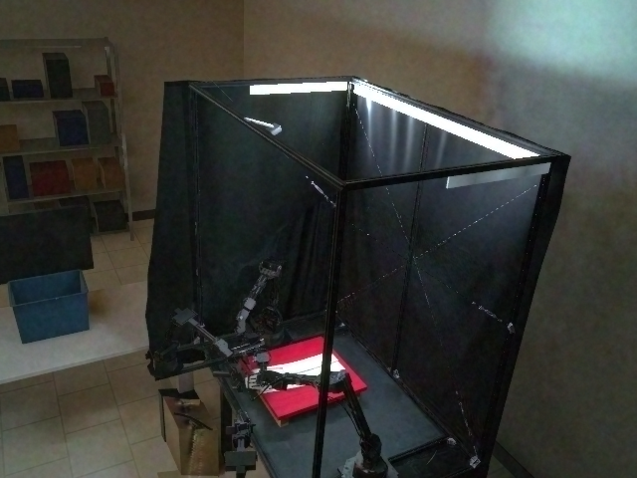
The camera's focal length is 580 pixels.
The distance from the camera to the blue crate at <62, 302> is 2.85 m.
In this image, the depth of the point at <281, 344> is roughly 2.88 m.
The point at <274, 90> lies at a distance from the blue crate at <62, 302> of about 1.48 m.
Looking through the camera, the point at <319, 134> is about 2.73 m away.
